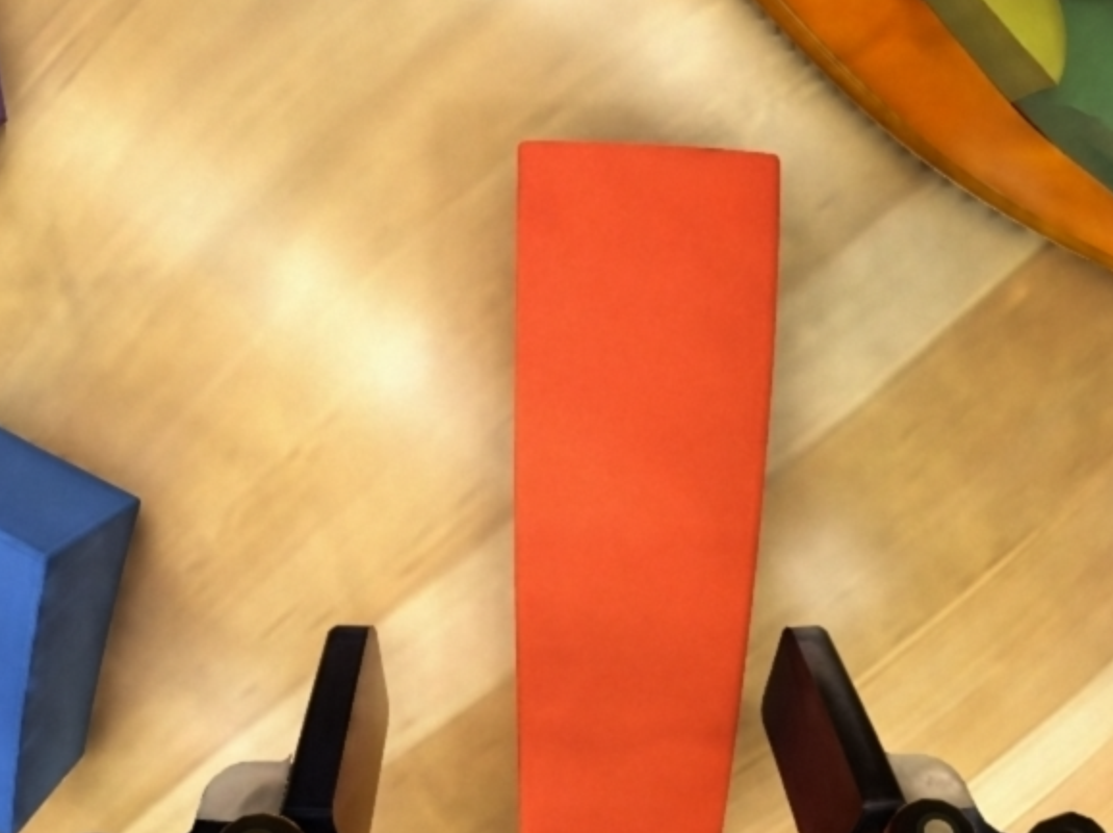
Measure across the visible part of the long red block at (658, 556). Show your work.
Physical span ≈ 3.6 cm
Edges: (514, 555), (756, 558)
Span in pixels = sqrt((756 - 514)^2 + (558 - 555)^2) = 242 px
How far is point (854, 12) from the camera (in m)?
0.100
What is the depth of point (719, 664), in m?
0.117
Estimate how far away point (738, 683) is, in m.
0.118
